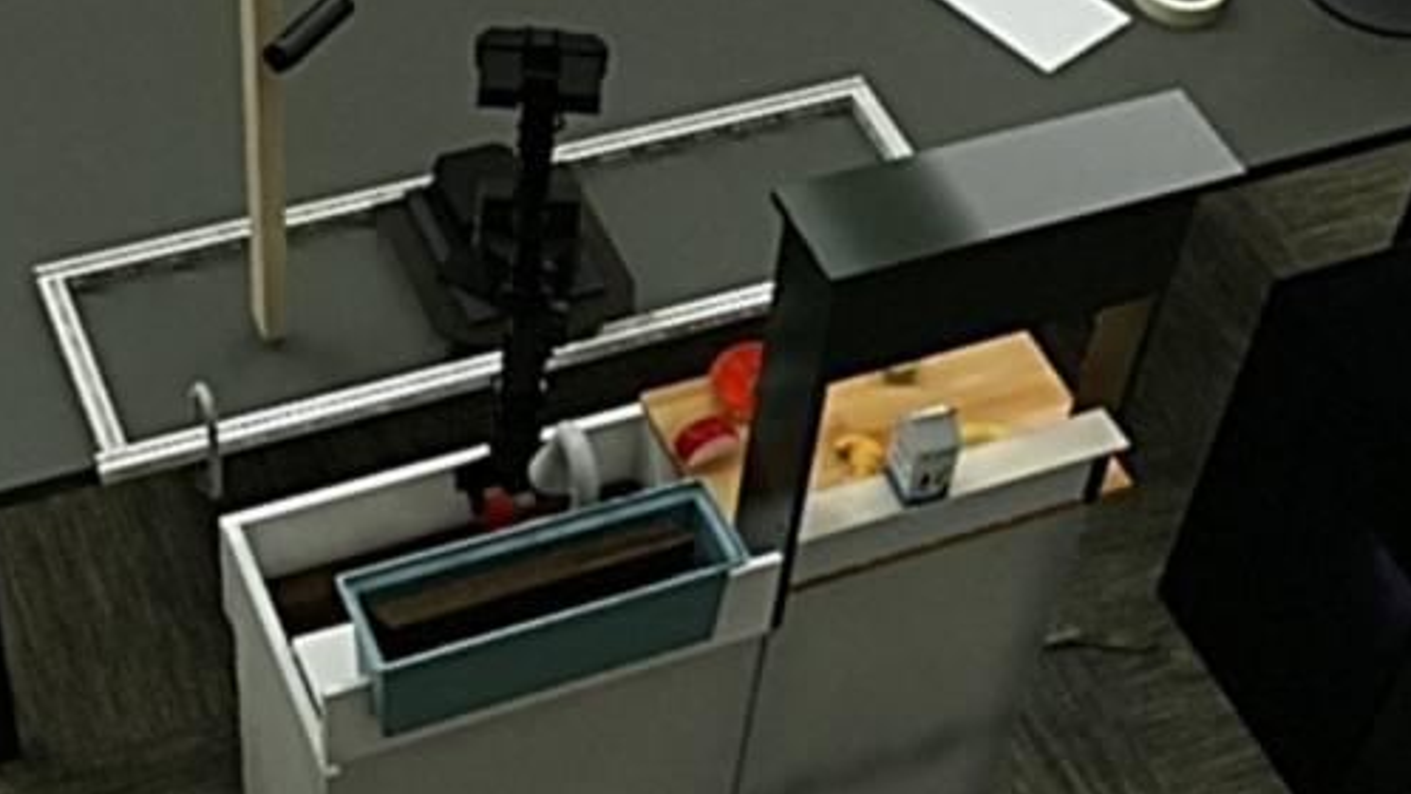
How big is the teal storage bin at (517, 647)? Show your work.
True size ≈ 31.9 cm
Edge pixels: (357, 658), (744, 551)
Size in pixels = √((744 - 357)² + (658 - 551)²) = 402 px
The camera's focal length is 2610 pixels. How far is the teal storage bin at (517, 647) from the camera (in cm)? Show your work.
Distance = focal length · true size / size in pixels = 2610 · 31.9 / 402 = 207.1 cm
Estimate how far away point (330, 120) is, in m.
2.613
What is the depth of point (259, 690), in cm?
227.4
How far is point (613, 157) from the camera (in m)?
2.606
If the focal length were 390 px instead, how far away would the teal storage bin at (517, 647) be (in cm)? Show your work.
Distance = focal length · true size / size in pixels = 390 · 31.9 / 402 = 30.9 cm
